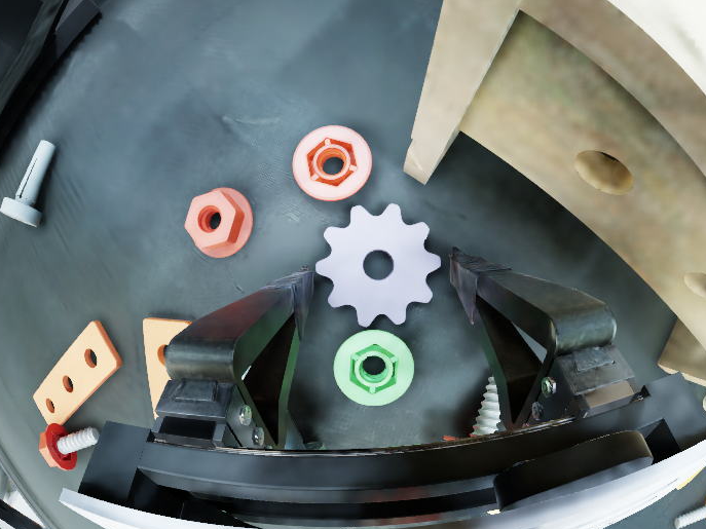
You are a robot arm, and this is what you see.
1. Where along the depth axis is the purple gear at (348,249), counting from the camera?
a) 0.146 metres
b) 0.070 metres
c) 0.305 metres
d) 0.033 metres
a
2. Tell me if the green round nut at (394,353) is beyond 0.07 metres from the camera.
a) No
b) Yes
b
3. Work out how far the screw at (59,442) is from the camera's viewpoint.
a) 0.218 metres
b) 0.100 metres
c) 0.147 metres
c
